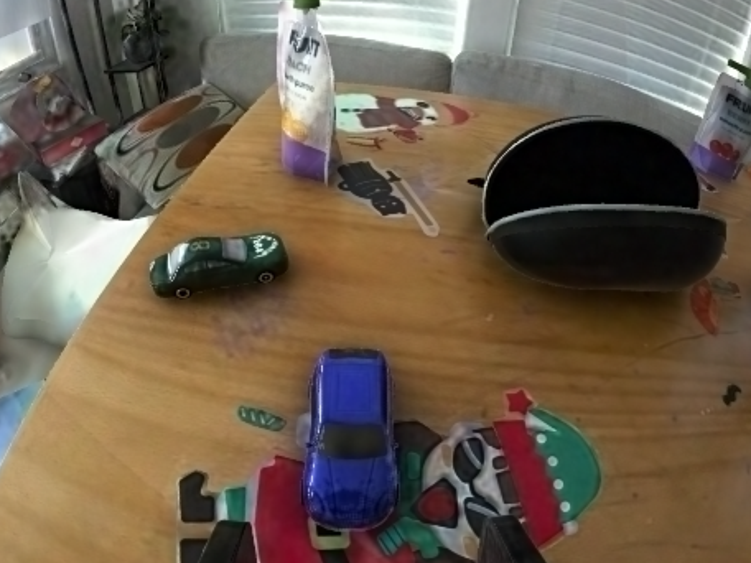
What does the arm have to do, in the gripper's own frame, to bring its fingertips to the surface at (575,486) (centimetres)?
8.6 centimetres right / 2.5 centimetres down / 5.3 centimetres forward

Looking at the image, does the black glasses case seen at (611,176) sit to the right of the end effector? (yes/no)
Yes

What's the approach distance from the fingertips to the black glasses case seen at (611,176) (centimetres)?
16.5 centimetres

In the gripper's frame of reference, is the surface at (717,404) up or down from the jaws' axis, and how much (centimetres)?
1.2 centimetres down

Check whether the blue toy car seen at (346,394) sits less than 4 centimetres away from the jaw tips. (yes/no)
No

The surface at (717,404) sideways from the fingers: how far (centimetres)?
18.8 centimetres right

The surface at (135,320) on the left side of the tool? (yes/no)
Yes

